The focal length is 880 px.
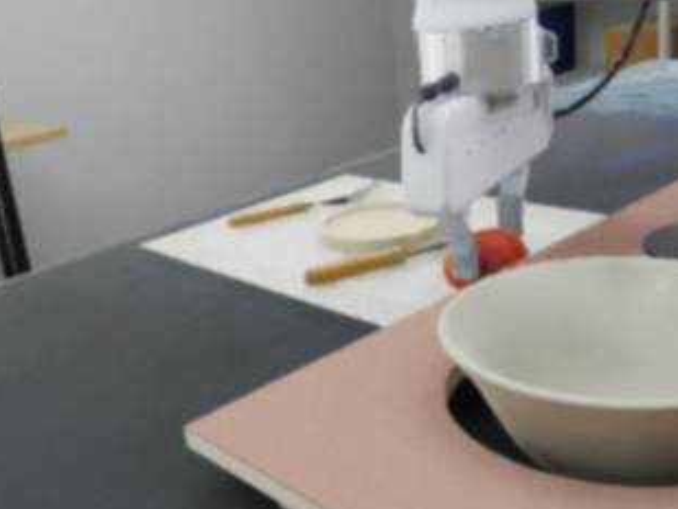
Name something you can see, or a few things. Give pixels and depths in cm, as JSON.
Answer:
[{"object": "knife", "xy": [349, 264], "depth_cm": 77.9}, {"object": "fork", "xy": [290, 209], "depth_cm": 98.5}, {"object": "beige bowl", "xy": [540, 334], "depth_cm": 52.8}]

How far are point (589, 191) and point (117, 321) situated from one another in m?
0.519

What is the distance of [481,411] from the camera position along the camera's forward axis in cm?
54.9

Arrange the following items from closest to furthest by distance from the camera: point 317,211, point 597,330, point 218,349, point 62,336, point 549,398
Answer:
point 549,398, point 597,330, point 218,349, point 62,336, point 317,211

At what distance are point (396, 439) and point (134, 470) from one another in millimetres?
171

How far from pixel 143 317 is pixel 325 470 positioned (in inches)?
14.45

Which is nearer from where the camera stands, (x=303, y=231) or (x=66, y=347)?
(x=66, y=347)

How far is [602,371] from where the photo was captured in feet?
1.732

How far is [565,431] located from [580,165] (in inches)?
27.68

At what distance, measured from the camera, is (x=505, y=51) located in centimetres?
61.5

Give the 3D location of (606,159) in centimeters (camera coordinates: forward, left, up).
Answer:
(107.9, -31.9, 11.5)

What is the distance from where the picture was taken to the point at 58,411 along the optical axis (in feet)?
1.975

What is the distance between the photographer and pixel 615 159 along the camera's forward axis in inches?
42.30

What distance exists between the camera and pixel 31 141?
2.346 meters

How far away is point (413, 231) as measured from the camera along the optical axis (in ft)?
2.743

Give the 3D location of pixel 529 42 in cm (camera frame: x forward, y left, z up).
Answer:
(62.5, -13.3, 14.8)

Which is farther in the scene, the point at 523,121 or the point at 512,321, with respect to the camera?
the point at 523,121

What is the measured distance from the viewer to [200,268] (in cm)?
85.8
